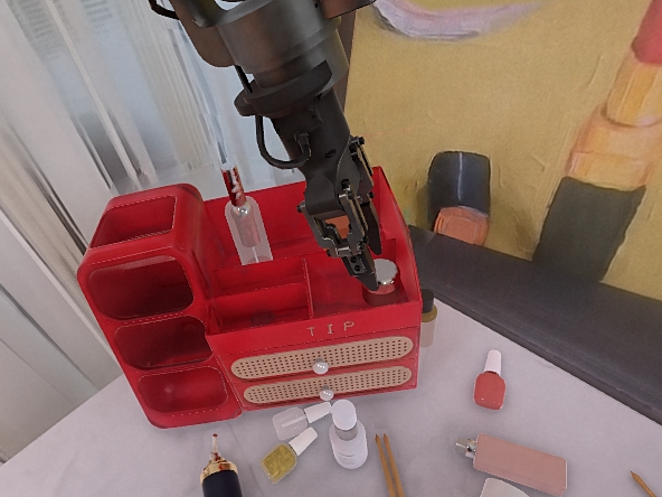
From this vantage point, how far off is the small pink bottle located at [529, 465], in cm? Roughly is fine. Number only.

42

Hey, how wide's the small pink bottle located at [529, 465], in cm? Roughly is fine. Number only.

4

Estimate the camera's range to the thin brown stick located at [382, 459]. [cm] Roughly is fine. Number only.

47

At what distance from the camera does the clear bottle located at [249, 235] appear, in cm? Roughly is fine. Number only.

48

